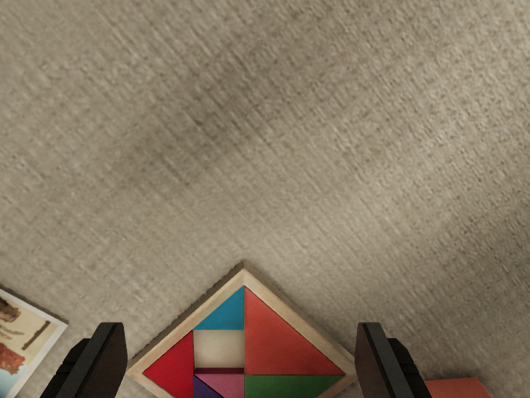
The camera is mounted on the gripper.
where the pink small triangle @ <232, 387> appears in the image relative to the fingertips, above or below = below
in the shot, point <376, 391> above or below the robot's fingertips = below
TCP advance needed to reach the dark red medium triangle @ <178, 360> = 8.9 cm
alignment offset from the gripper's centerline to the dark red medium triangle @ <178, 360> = 4.9 cm left, then 10.3 cm down
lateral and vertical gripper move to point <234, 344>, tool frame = 1.0 cm left, then 9.4 cm down
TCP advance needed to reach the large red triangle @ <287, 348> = 8.9 cm
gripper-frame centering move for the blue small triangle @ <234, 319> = 0.9 cm left, then 6.9 cm down
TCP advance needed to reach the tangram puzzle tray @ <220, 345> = 9.5 cm
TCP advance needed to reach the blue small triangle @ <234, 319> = 8.9 cm
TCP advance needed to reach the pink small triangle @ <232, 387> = 8.8 cm
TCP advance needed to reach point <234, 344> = 9.5 cm
